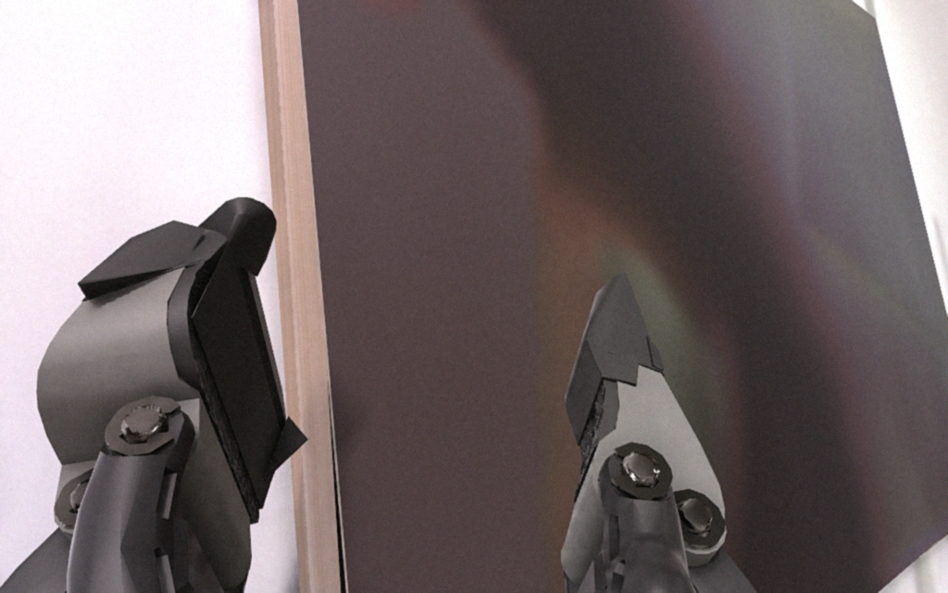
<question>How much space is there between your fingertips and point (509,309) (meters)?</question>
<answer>0.053m.</answer>
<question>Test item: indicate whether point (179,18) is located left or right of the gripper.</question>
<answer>Left.</answer>
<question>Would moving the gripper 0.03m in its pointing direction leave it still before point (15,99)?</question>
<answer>Yes.</answer>
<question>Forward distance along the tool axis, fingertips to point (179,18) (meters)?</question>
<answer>0.087m.</answer>
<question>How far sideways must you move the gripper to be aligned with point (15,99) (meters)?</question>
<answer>0.106m left.</answer>
